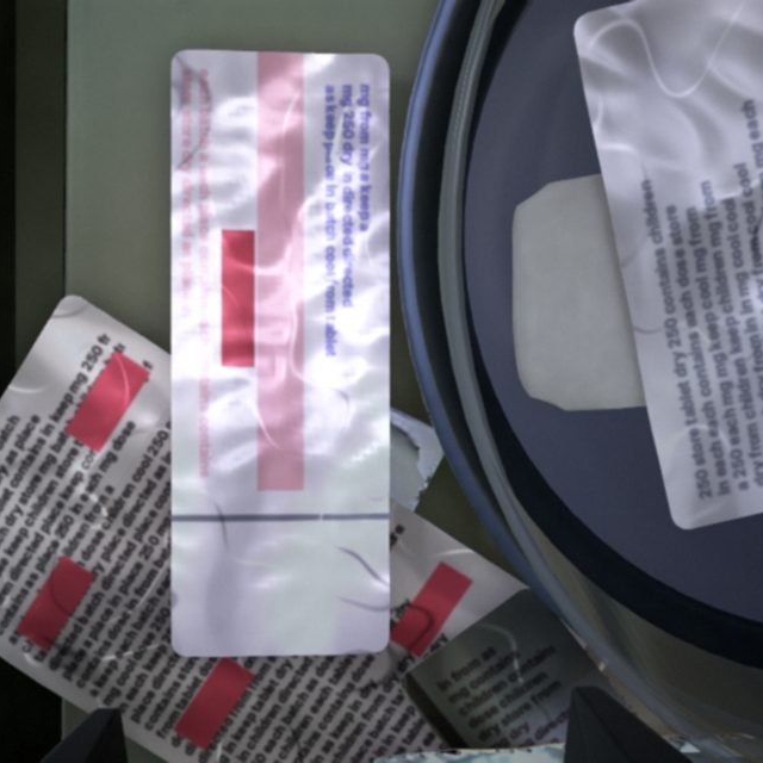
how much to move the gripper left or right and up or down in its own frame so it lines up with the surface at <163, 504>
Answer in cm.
Move the gripper 3.4 cm left and 1.3 cm down.
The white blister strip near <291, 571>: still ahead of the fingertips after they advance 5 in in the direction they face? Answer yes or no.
no
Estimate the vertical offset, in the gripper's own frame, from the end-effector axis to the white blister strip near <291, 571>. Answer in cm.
It's 2.1 cm down in the gripper's frame.
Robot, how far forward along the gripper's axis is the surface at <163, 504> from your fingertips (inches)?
Still 2.9 in.
